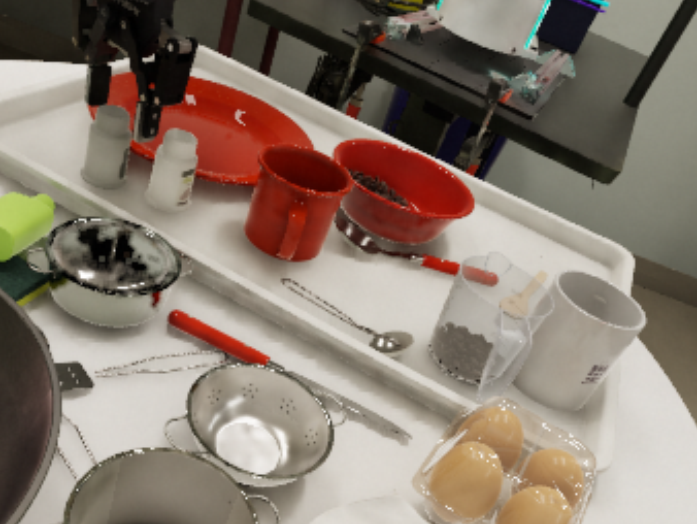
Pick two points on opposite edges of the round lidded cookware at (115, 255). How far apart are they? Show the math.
Physical size ≈ 9.6 cm
Opposite edges: (49, 255), (175, 255)
Size in the image = 175 - 49 = 126 px
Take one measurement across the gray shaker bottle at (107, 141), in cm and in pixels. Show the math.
Physical size ≈ 7.5 cm
Opposite edges: (102, 187), (111, 105)
Size in the image = sqrt((111 - 102)^2 + (187 - 105)^2) = 82 px
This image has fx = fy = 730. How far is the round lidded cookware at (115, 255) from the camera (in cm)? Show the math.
Depth = focal length * physical size / size in the image = 730 * 9.6 / 126 = 55.6 cm
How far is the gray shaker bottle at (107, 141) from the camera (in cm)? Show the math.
Depth = focal length * physical size / size in the image = 730 * 7.5 / 82 = 66.8 cm
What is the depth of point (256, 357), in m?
0.555
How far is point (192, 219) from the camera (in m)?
0.692
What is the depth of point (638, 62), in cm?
166.1
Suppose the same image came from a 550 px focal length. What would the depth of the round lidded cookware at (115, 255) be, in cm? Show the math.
Depth = focal length * physical size / size in the image = 550 * 9.6 / 126 = 41.9 cm
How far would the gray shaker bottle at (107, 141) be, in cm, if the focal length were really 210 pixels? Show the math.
Depth = focal length * physical size / size in the image = 210 * 7.5 / 82 = 19.2 cm
